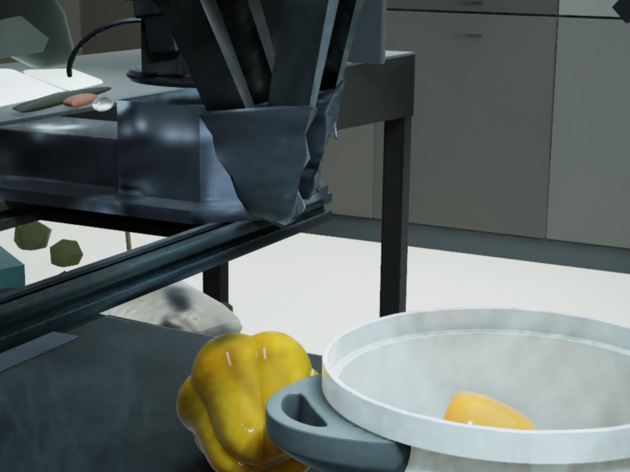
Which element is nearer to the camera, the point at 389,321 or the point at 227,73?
the point at 227,73

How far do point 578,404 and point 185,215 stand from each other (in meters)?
0.364

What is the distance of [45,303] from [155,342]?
56mm

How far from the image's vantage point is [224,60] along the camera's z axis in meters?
0.292

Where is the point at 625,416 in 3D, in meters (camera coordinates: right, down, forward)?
(0.103, 0.060, 0.413)

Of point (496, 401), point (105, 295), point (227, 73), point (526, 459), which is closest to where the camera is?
point (227, 73)

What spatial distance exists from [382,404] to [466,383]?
10.2 cm

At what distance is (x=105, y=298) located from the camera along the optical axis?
2.067ft

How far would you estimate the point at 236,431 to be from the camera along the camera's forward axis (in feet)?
1.305

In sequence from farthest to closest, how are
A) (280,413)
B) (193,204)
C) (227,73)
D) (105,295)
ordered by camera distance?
1. (193,204)
2. (105,295)
3. (280,413)
4. (227,73)

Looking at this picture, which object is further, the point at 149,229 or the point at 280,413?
the point at 149,229

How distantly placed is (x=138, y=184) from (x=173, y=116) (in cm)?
5.2

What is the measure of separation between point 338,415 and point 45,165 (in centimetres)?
51.9

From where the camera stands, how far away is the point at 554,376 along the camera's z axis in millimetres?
429

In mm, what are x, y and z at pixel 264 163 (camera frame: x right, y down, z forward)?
(-12, -18, 301)

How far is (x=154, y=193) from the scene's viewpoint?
2.551 feet

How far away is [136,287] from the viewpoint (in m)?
0.652

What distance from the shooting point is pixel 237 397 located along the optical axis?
0.408 meters

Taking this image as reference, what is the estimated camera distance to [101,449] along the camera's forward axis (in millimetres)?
455

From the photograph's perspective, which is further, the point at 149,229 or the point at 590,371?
the point at 149,229

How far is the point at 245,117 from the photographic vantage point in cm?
29.5

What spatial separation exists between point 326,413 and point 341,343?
0.145 feet

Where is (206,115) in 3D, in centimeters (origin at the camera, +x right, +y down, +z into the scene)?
(-2.6, -2.9, 29.6)
